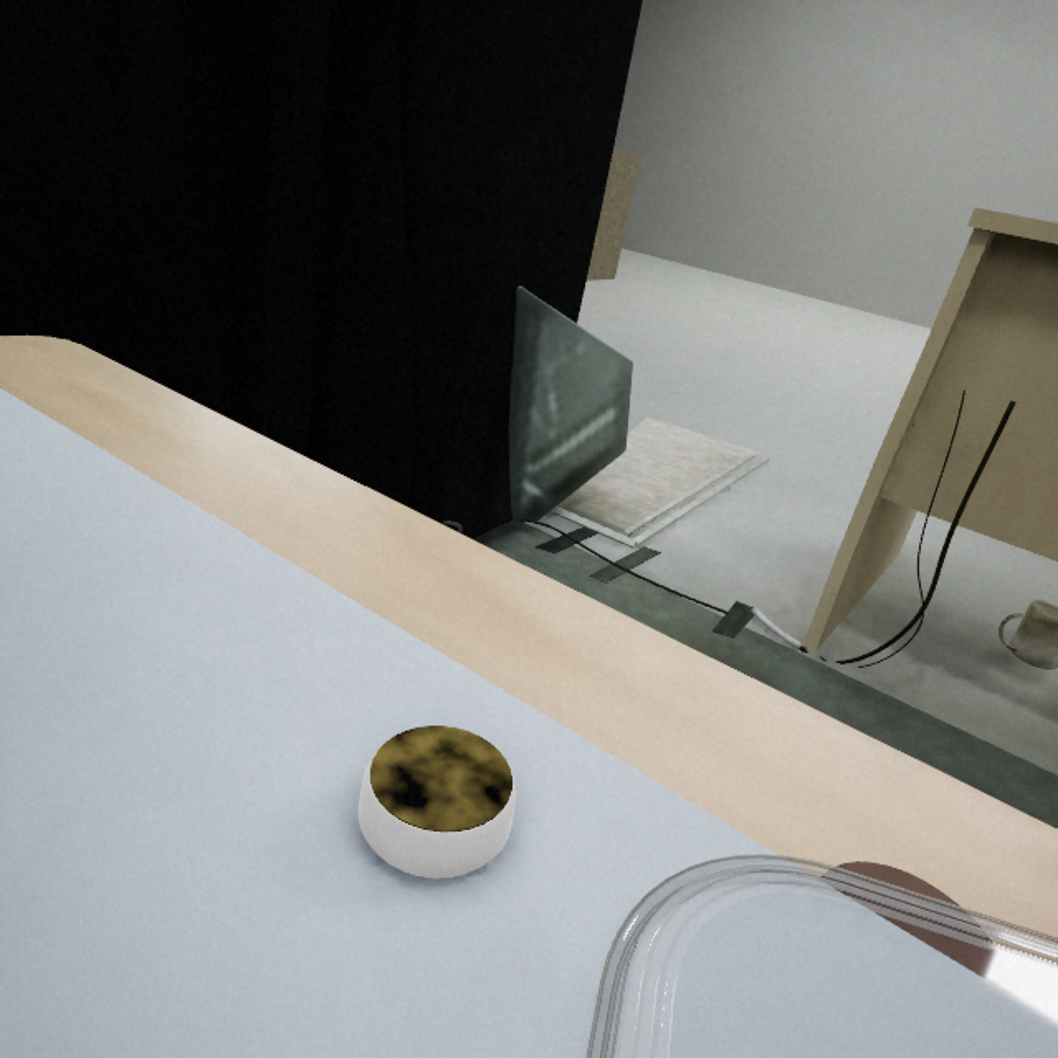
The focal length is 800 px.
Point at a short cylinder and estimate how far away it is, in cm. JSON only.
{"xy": [420, 795], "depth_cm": 17.6}
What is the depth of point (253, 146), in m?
1.403
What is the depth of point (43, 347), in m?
0.486
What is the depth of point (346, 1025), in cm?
14.4
